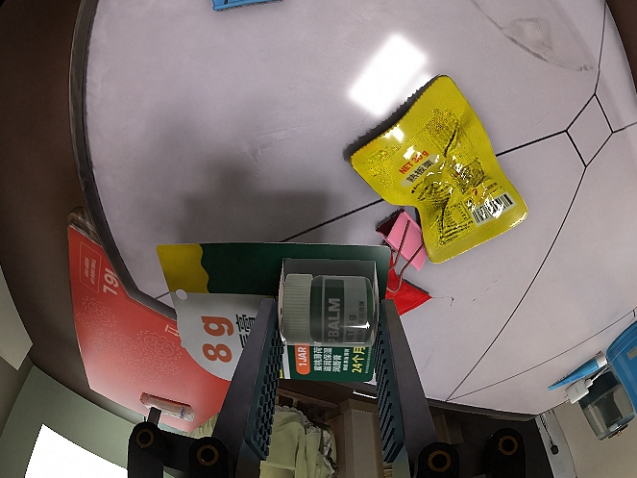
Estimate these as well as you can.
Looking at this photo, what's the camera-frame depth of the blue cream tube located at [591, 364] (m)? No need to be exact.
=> 0.33m
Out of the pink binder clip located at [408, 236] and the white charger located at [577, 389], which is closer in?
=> The pink binder clip
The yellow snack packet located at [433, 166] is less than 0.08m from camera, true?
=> No
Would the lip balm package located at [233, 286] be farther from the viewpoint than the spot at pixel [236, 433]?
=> Yes
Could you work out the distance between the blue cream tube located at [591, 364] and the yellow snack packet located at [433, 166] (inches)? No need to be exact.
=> 22in
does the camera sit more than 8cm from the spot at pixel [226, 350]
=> Yes
